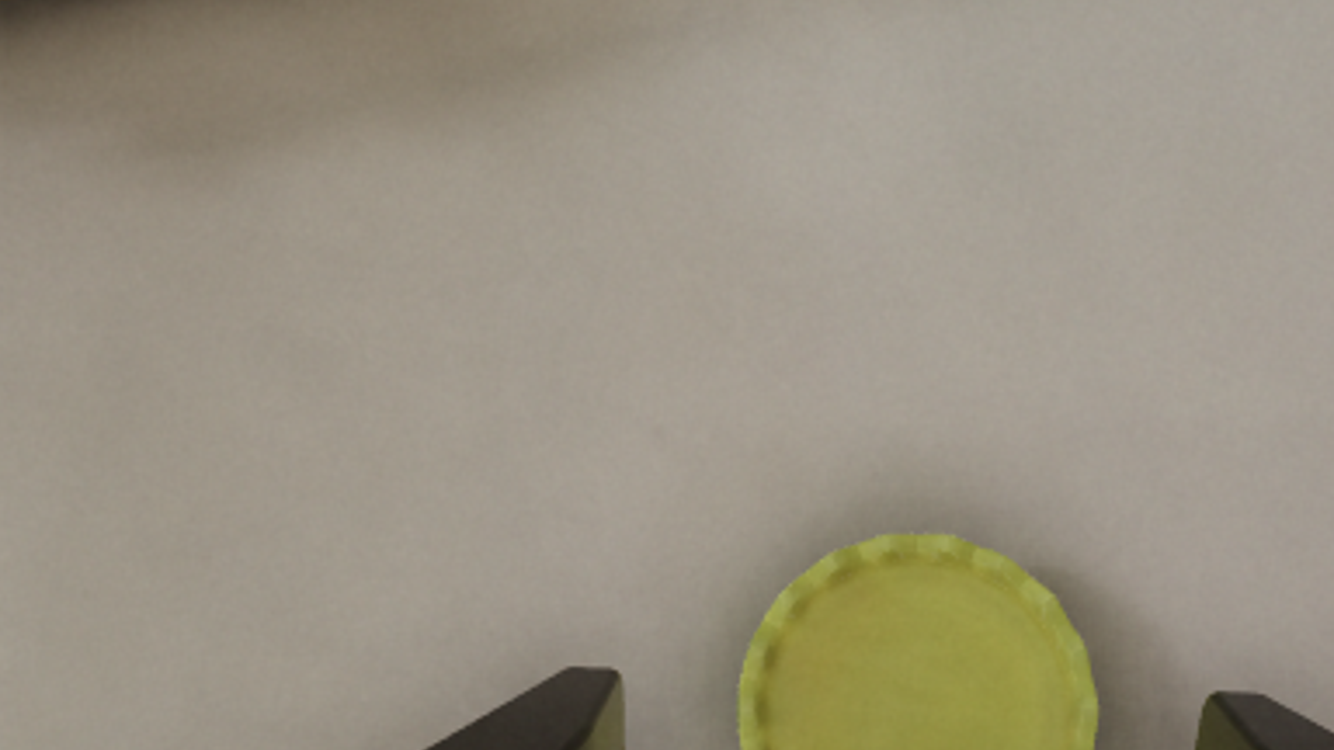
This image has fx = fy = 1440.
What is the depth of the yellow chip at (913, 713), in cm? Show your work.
Real span ≈ 3.2 cm
Edges: (737, 713), (1097, 713)
Apparent span = 1097 - 737 = 360 px
Distance = focal length * real span / apparent span = 1440 * 3.2 / 360 = 12.8 cm
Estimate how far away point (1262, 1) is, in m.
0.148
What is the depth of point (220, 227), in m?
0.138
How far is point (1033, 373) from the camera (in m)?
0.139
